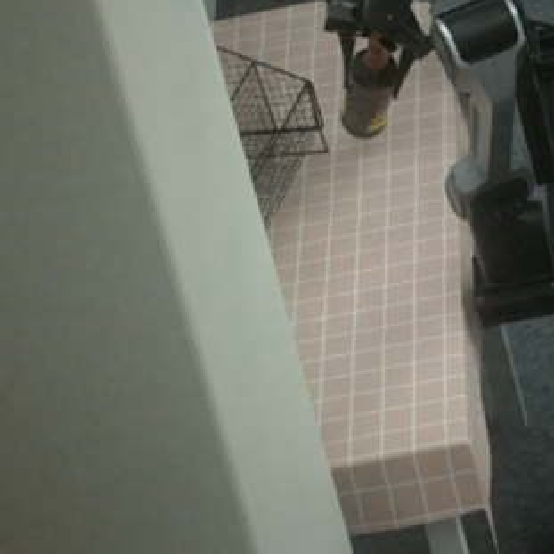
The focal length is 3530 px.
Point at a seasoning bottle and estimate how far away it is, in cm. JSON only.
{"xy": [371, 79], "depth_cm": 453.2}
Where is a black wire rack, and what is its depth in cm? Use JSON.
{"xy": [243, 134], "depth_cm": 461.8}
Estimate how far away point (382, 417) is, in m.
4.154
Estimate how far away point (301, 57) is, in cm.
498.6
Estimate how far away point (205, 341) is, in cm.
326.2
